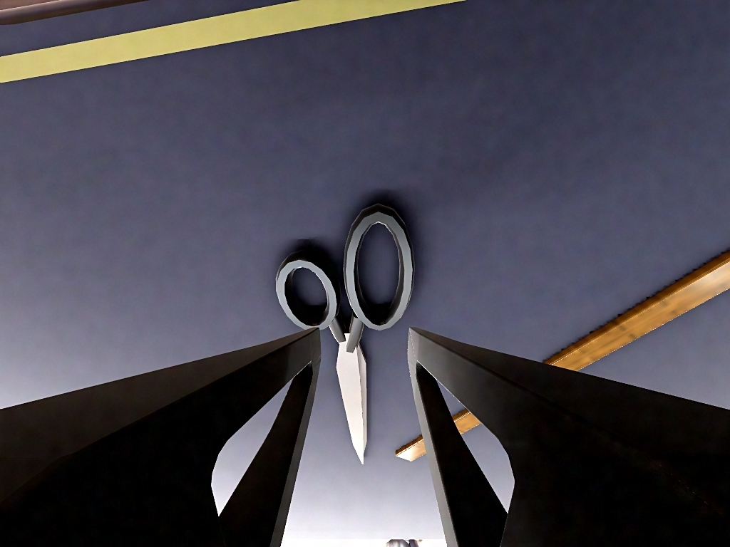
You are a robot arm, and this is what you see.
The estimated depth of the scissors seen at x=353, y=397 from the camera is 19 cm.
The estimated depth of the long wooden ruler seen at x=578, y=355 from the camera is 16 cm.
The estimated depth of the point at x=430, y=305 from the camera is 15 cm.
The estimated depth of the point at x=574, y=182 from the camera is 11 cm.
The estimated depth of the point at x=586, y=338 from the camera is 16 cm.
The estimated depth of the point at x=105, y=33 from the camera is 9 cm.
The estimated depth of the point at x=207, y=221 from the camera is 12 cm.
